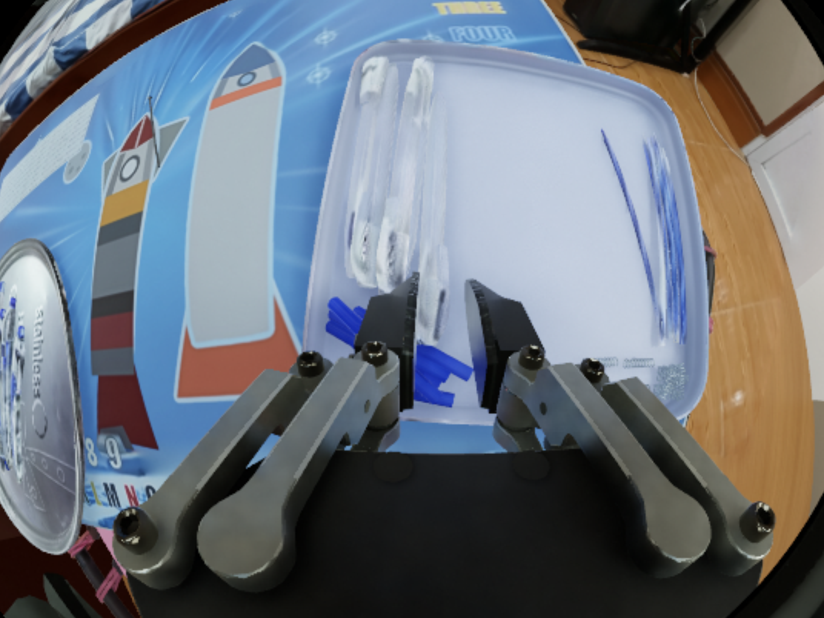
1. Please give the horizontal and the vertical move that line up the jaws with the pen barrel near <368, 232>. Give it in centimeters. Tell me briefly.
Slide 3.0 cm left and 1.7 cm up.
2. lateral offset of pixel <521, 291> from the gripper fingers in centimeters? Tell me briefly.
Close to 3.6 cm right.
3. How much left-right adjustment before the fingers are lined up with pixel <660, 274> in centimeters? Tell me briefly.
Should be 11.1 cm right.
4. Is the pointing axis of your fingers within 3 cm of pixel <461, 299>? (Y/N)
Y
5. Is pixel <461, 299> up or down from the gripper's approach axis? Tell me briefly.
The gripper should go down.
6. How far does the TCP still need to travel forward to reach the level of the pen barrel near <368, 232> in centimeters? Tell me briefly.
1.4 cm forward.
